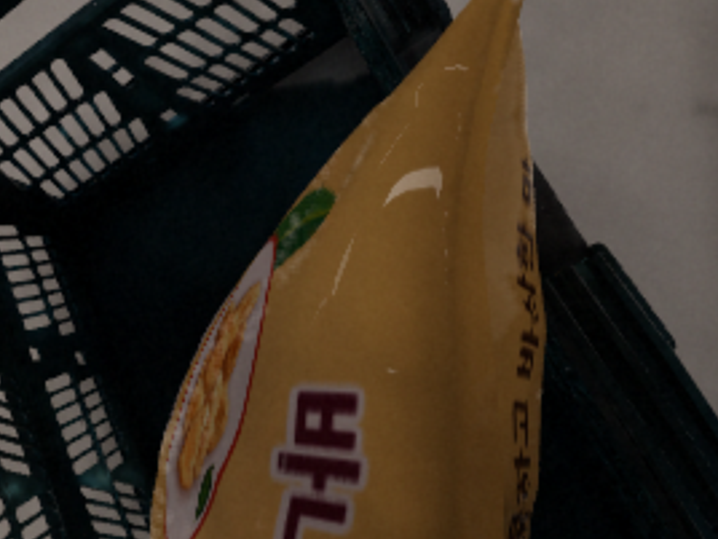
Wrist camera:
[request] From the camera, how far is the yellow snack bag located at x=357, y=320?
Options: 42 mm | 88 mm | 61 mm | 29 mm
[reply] 88 mm
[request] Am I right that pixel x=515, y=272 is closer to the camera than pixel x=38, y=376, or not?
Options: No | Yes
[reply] Yes
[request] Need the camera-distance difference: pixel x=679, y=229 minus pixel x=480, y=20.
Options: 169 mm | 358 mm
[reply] 169 mm
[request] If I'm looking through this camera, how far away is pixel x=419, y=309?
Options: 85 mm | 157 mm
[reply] 85 mm
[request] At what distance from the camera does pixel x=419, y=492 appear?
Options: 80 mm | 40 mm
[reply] 80 mm
